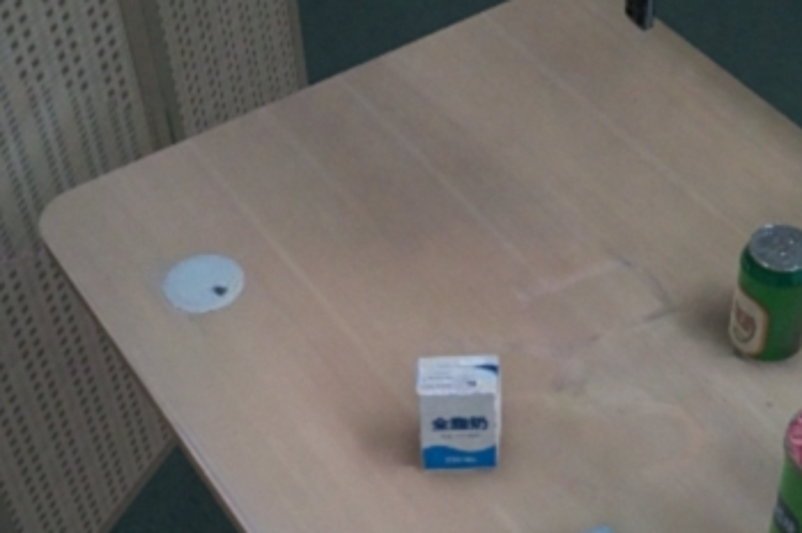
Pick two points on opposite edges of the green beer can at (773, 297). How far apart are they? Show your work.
Physical span ≈ 12.2 cm
Edge pixels: (763, 362), (786, 225)
Apparent span = √((786 - 763)² + (362 - 225)²) = 139 px
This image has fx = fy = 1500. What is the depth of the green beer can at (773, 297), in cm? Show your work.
Distance from the camera = focal length · physical span / apparent span = 1500 · 12.2 / 139 = 131.7 cm
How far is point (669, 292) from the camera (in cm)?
138.0
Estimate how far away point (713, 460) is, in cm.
125.0
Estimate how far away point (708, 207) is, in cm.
145.3
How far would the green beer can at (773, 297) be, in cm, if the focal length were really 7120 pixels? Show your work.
Distance from the camera = focal length · physical span / apparent span = 7120 · 12.2 / 139 = 624.9 cm
